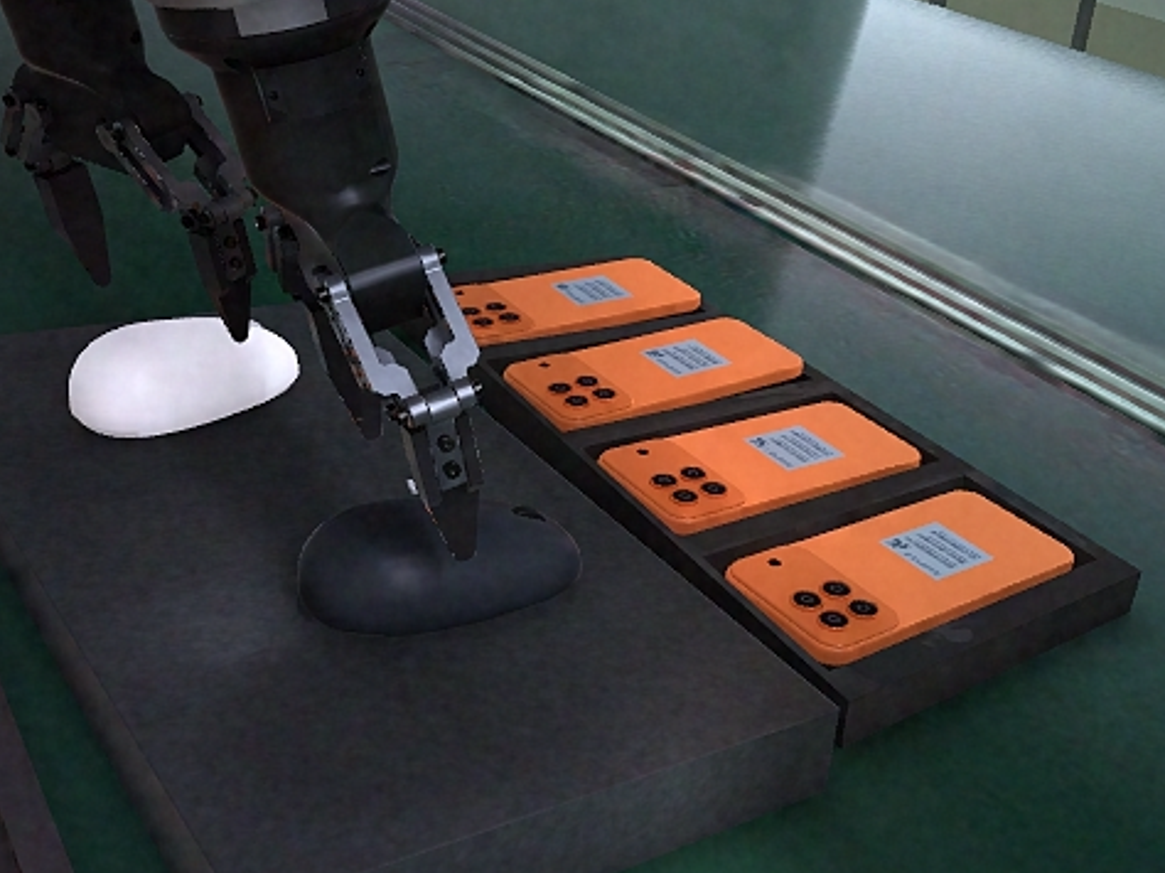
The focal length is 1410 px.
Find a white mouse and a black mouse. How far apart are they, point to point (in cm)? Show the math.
White mouse: at (143, 379), depth ≈ 64.3 cm
Black mouse: at (364, 574), depth ≈ 51.3 cm
Gap across the image ≈ 15.8 cm
Depth gap = 64.3 - 51.3 = 13.0 cm
Distance = √(gap across the image² + depth gap²) = √(15.8² + 13.0²) = 20.5 cm
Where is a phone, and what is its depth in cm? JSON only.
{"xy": [694, 375], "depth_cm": 78.6}
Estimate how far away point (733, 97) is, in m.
1.49
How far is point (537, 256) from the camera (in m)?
1.00
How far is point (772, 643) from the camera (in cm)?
58.0
